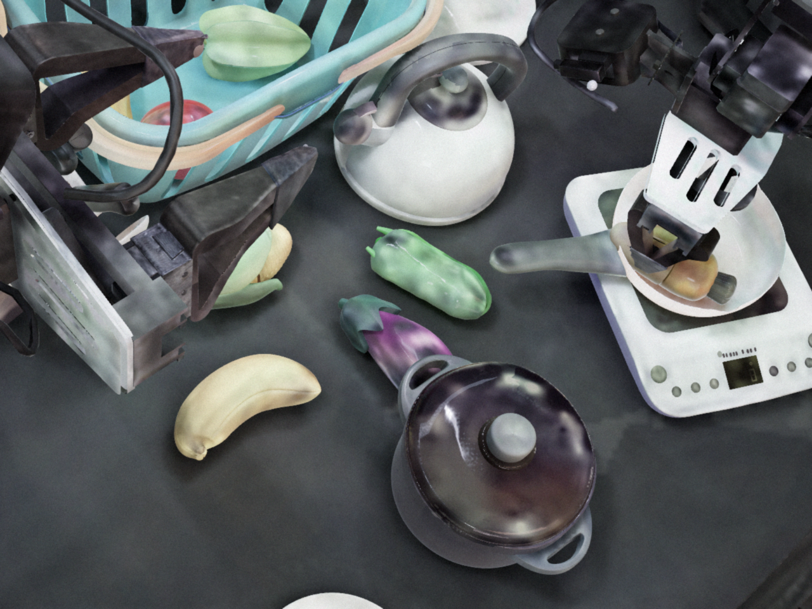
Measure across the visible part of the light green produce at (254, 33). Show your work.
Physical span ~ 4.8 cm
Opposite edges: (252, 7), (258, 78)
Span in the image = sqrt((258 - 252)**2 + (78 - 7)**2) = 71 px
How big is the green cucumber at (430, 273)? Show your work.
Physical span ~ 8.5 cm
Opposite edges: (375, 242), (490, 306)
Span in the image = sqrt((490 - 375)**2 + (306 - 242)**2) = 132 px
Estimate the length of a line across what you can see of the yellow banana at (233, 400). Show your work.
Physical span ~ 8.5 cm
Opposite edges: (174, 433), (301, 364)
Span in the image = sqrt((301 - 174)**2 + (433 - 364)**2) = 145 px
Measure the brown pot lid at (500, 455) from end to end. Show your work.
Physical span ~ 11.3 cm
Opposite edges: (428, 383), (569, 524)
Span in the image = sqrt((569 - 428)**2 + (524 - 383)**2) = 199 px
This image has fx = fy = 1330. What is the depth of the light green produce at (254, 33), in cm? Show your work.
Depth = focal length * physical span / span in the image = 1330 * 4.8 / 71 = 89.9 cm
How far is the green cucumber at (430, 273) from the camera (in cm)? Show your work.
Depth = focal length * physical span / span in the image = 1330 * 8.5 / 132 = 85.6 cm
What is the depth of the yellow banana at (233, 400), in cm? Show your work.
Depth = focal length * physical span / span in the image = 1330 * 8.5 / 145 = 78.0 cm
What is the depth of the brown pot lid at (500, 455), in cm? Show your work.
Depth = focal length * physical span / span in the image = 1330 * 11.3 / 199 = 75.5 cm
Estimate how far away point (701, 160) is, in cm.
76.2
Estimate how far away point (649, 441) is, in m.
0.869
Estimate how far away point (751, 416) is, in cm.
89.9
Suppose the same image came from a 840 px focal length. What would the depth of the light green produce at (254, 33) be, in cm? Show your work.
Depth = focal length * physical span / span in the image = 840 * 4.8 / 71 = 56.8 cm
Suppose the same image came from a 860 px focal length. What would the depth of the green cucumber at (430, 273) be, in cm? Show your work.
Depth = focal length * physical span / span in the image = 860 * 8.5 / 132 = 55.4 cm
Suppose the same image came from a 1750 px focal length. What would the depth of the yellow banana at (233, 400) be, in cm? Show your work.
Depth = focal length * physical span / span in the image = 1750 * 8.5 / 145 = 102.6 cm
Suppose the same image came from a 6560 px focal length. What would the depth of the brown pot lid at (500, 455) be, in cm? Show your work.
Depth = focal length * physical span / span in the image = 6560 * 11.3 / 199 = 372.5 cm
